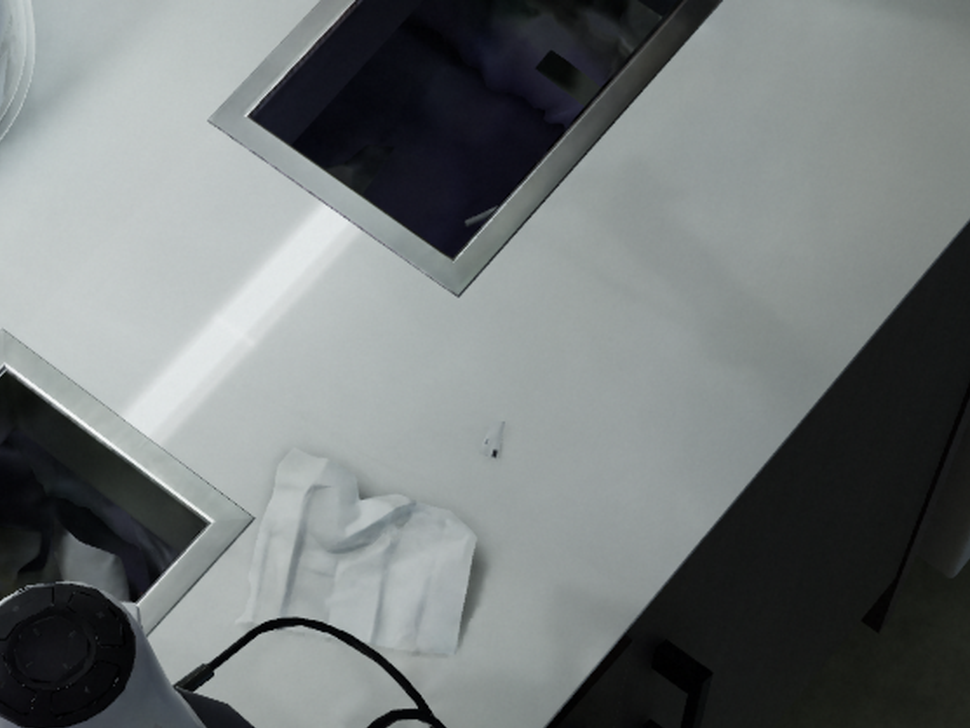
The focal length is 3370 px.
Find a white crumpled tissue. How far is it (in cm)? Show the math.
Location: (323, 521)
Endpoints: (258, 535), (469, 574)
Apparent size = sqrt((469 - 258)^2 + (574 - 535)^2) = 215 px
Physical size ≈ 12.0 cm
Distance = focal length * physical size / apparent size = 3370 * 12.0 / 215 = 188.1 cm
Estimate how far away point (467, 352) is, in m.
1.921
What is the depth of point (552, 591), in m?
1.866
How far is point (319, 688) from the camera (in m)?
1.839
